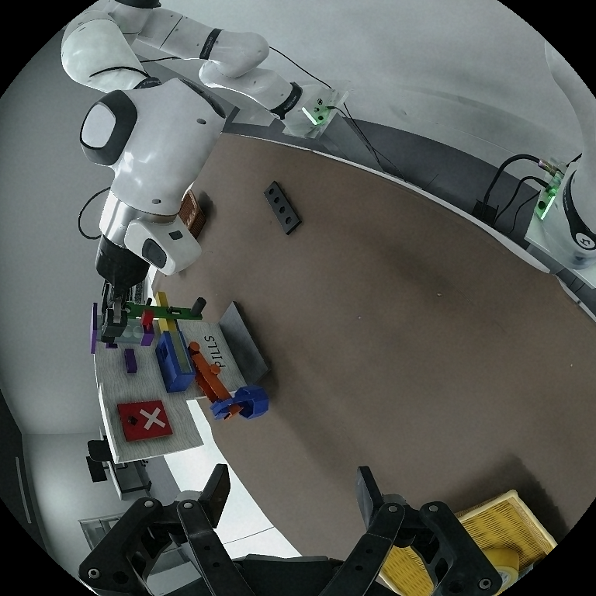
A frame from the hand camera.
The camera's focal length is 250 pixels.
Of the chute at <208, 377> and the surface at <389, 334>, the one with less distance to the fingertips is the surface at <389, 334>.
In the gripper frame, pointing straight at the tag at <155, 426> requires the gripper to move down.
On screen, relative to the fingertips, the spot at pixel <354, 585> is lower.
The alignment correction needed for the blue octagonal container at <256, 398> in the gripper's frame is 0.076 metres left and 0.072 metres down.
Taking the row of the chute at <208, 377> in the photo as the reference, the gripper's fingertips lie below it.
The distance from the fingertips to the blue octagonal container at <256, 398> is 0.331 metres.
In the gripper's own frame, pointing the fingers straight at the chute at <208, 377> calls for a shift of 0.163 metres left and 0.029 metres down.
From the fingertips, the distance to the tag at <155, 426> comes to 0.311 metres.
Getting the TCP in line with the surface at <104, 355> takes 0.352 metres left and 0.011 metres up.
